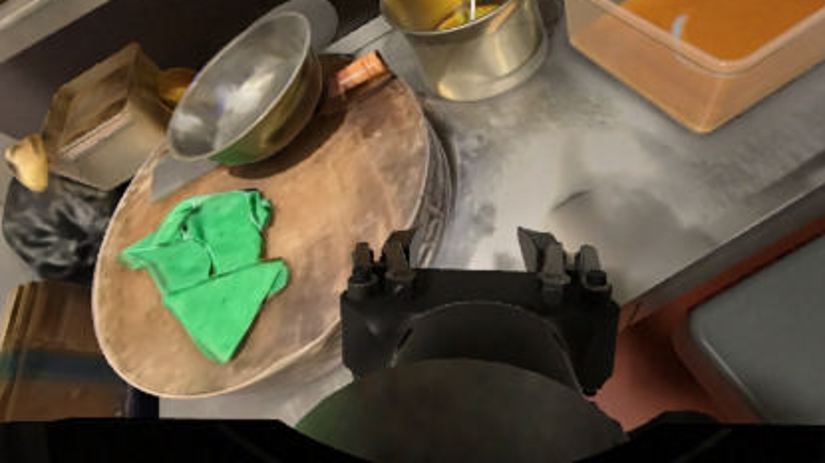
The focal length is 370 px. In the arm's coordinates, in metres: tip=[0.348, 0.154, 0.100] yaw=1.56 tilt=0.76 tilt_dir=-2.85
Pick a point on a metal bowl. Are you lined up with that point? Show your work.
Metal bowl: at (233, 88)
Going straight down, the gripper lands at: (508, 292)
Error right in the picture ≈ -0.323 m
Error up in the picture ≈ 0.251 m
Picture right, in the arm's axes = (cos(yaw), sin(yaw)) = (cos(1.56), sin(1.56)) = (0.011, 1.000)
Picture up, in the arm's axes = (-sin(yaw), cos(yaw)) = (-1.000, 0.011)
Move = error right * picture right + error up * picture up = -0.323 * (0.011, 1.000) + 0.251 * (-1.000, 0.011) = (-0.255, -0.320) m
Target = tip + move = (0.348, 0.154) + (-0.255, -0.320) = (0.093, -0.166) m
Distance to move = sqrt((-0.255)^2 + (-0.320)^2) = 0.409 m
Lined up (within 0.02 m)? 0.409 >= 0.02, so no
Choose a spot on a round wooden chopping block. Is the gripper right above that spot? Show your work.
Round wooden chopping block: at (340, 171)
Going straight down, the gripper lands at: (508, 292)
Error right in the picture ≈ -0.157 m
Error up in the picture ≈ 0.114 m
Picture right, in the arm's axes = (cos(yaw), sin(yaw)) = (cos(1.56), sin(1.56)) = (0.011, 1.000)
Picture up, in the arm's axes = (-sin(yaw), cos(yaw)) = (-1.000, 0.011)
Move = error right * picture right + error up * picture up = -0.157 * (0.011, 1.000) + 0.114 * (-1.000, 0.011) = (-0.116, -0.156) m
Target = tip + move = (0.348, 0.154) + (-0.116, -0.156) = (0.232, -0.002) m
Distance to move = sqrt((-0.116)^2 + (-0.156)^2) = 0.194 m
Lined up (within 0.02 m)? 0.194 >= 0.02, so no
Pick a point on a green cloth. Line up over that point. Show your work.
Green cloth: at (209, 271)
Going straight down, the gripper lands at: (508, 292)
Error right in the picture ≈ -0.282 m
Error up in the picture ≈ 0.012 m
Picture right, in the arm's axes = (cos(yaw), sin(yaw)) = (cos(1.56), sin(1.56)) = (0.011, 1.000)
Picture up, in the arm's axes = (-sin(yaw), cos(yaw)) = (-1.000, 0.011)
Move = error right * picture right + error up * picture up = -0.282 * (0.011, 1.000) + 0.012 * (-1.000, 0.011) = (-0.015, -0.282) m
Target = tip + move = (0.348, 0.154) + (-0.015, -0.282) = (0.333, -0.128) m
Distance to move = sqrt((-0.015)^2 + (-0.282)^2) = 0.282 m
Already lined up (within 0.02 m)? 0.282 >= 0.02, so no
